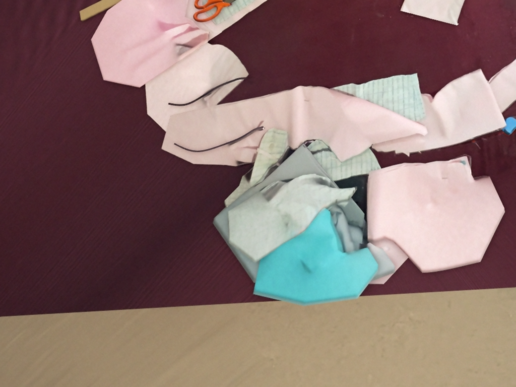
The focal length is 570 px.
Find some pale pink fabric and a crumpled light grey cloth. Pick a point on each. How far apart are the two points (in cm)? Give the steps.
Pale pink fabric: at (209, 59), depth ≈ 139.5 cm
Crumpled light grey cloth: at (295, 209), depth ≈ 120.5 cm
Difference in the image plane ≈ 40.9 cm
Depth difference = 139.5 - 120.5 = 19.0 cm
Distance = √(difference in the image plane² + depth difference²) = √(40.9² + 19.0²) = 45.1 cm
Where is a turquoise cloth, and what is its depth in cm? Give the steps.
Position in the image: (343, 278)
Opposite edges: (287, 241), (335, 301)
Apparent span = √((335 - 287)² + (301 - 241)²) = 77 px
True span ≈ 15.8 cm
Distance from the camera = focal length · true span / apparent span = 570 · 15.8 / 77 = 117.0 cm
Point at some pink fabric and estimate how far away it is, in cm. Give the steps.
Position in the image: (424, 195)
Opposite edges: (366, 224), (502, 205)
Apparent span = √((502 - 366)² + (224 - 205)²) = 137 px
True span ≈ 25.9 cm
Distance from the camera = focal length · true span / apparent span = 570 · 25.9 / 137 = 107.8 cm
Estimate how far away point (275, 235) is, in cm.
121.6
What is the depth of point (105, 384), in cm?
233.1
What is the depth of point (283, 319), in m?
2.089
